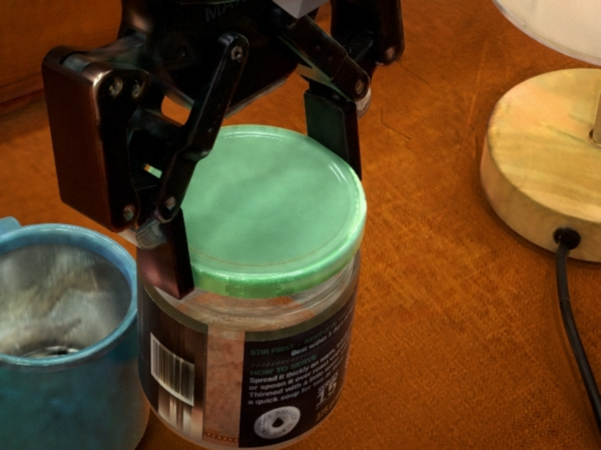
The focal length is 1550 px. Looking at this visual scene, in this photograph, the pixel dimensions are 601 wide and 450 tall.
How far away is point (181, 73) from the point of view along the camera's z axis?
50.7 cm

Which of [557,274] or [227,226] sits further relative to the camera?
[557,274]

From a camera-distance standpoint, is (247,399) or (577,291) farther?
(577,291)

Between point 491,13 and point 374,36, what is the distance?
37.2 cm

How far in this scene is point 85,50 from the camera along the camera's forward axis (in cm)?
49.6

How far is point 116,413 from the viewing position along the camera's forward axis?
64.8cm

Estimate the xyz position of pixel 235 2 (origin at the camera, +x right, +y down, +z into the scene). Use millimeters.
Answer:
(-21, -74, 513)

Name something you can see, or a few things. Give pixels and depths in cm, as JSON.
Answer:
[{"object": "lamp cord", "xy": [560, 283], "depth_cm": 73.6}]

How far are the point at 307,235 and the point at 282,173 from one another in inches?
1.36

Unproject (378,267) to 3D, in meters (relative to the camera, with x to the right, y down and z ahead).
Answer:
(0.039, 0.021, 0.773)

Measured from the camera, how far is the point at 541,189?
0.775 metres

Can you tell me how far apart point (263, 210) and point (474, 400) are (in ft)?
0.636

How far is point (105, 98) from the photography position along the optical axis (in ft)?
1.579

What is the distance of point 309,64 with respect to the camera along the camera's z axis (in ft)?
1.796

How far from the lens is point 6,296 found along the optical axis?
67.9 cm

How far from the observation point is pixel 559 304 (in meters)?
0.730

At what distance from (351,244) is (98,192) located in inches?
4.16
